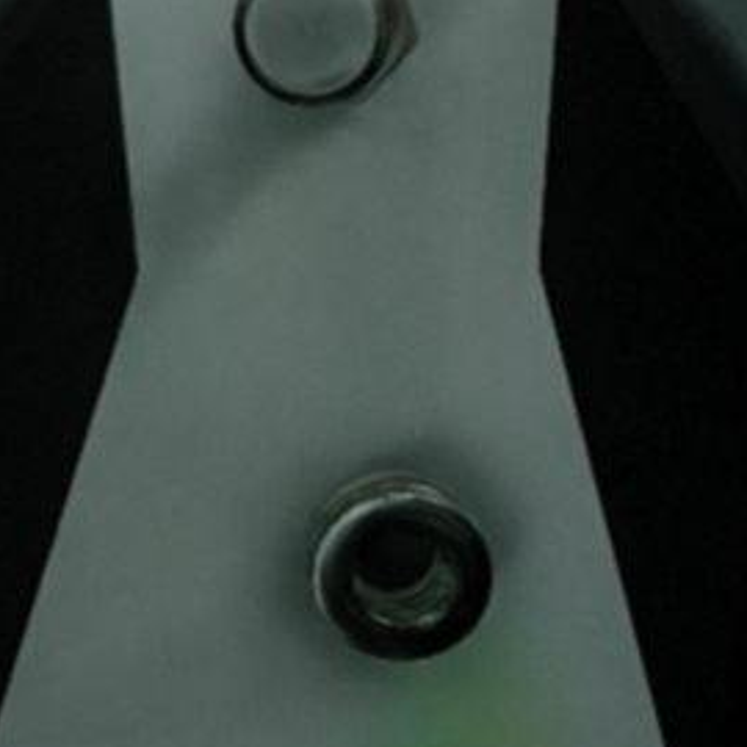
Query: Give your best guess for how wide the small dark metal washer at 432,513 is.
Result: 1.9 centimetres
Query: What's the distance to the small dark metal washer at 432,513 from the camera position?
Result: 13.2 centimetres
